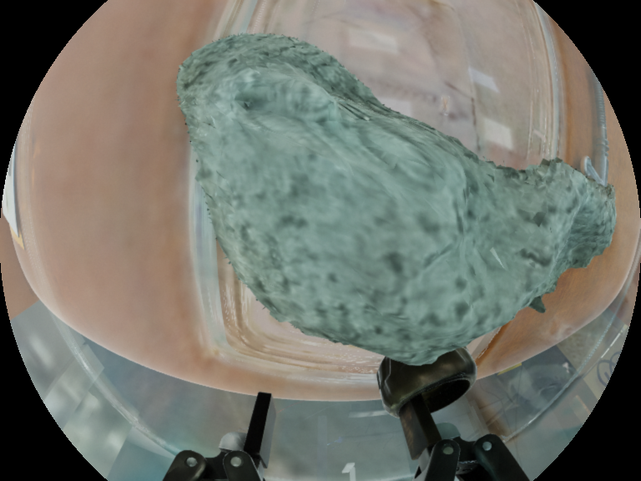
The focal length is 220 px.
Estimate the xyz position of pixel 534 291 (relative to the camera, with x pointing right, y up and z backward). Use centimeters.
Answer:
(9.0, -2.2, -6.0)

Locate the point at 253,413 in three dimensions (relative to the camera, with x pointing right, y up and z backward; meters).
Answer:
(-0.031, -0.080, -0.077)

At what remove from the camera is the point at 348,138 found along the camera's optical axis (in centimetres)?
4.0

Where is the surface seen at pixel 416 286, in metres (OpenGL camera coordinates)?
(0.016, -0.008, -0.034)

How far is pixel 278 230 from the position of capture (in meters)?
0.043

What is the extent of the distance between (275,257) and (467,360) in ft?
0.363

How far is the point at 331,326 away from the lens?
0.046 metres

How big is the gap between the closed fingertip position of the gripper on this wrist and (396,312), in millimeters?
96

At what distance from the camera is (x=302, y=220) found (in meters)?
0.040

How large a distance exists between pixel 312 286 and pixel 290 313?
1.0 centimetres

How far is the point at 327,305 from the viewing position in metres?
0.045

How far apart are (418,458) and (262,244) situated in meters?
0.118

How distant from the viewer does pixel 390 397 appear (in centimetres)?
9.0

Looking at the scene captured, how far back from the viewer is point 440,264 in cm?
3.4

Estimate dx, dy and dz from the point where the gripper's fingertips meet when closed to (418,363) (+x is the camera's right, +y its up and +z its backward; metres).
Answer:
(0.018, 0.050, 0.049)

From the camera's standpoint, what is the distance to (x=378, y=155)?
0.120ft

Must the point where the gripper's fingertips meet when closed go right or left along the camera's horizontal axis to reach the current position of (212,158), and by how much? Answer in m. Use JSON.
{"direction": "left", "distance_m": 0.034}

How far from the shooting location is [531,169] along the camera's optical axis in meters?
0.038

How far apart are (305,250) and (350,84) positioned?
2.37 inches

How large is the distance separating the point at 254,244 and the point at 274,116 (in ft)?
0.093
